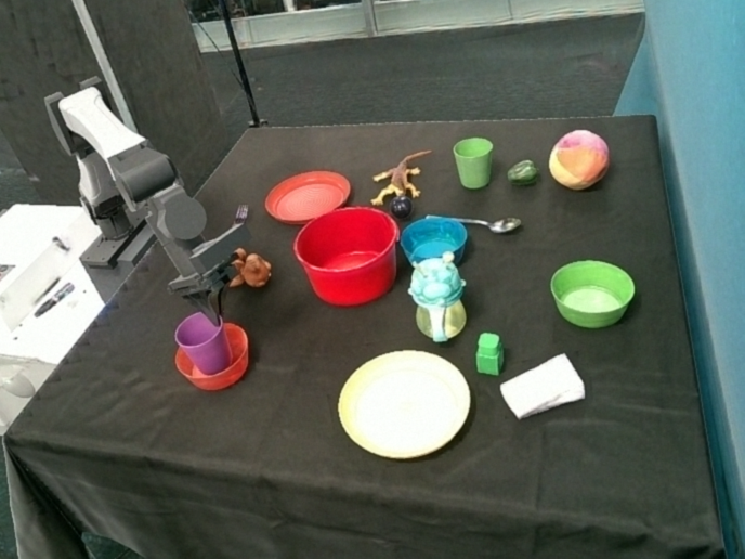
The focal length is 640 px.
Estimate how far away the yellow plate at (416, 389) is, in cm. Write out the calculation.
Actual size: about 18.1 cm
Edge pixels: (339, 404), (469, 404)
Size in pixels = 469 - 339 = 130 px
Distance from the camera = focal length * actual size / size in pixels = 640 * 18.1 / 130 = 89.1 cm
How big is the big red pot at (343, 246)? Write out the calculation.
Actual size: about 16.6 cm
Edge pixels: (295, 256), (395, 256)
Size in pixels = 395 - 295 = 100 px
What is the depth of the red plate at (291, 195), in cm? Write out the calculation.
Actual size: about 18.3 cm
Edge pixels: (269, 214), (346, 178)
Size in pixels = sqrt((346 - 269)^2 + (214 - 178)^2) = 85 px
Distance from the camera = focal length * actual size / size in pixels = 640 * 18.3 / 85 = 137.8 cm
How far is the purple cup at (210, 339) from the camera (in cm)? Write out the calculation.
Actual size: about 6.8 cm
Edge pixels: (188, 357), (224, 329)
Size in pixels = sqrt((224 - 188)^2 + (357 - 329)^2) = 46 px
Distance from the camera = focal length * actual size / size in pixels = 640 * 6.8 / 46 = 94.6 cm
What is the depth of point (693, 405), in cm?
81.9
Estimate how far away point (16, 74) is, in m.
2.320
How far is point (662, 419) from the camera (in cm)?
81.2
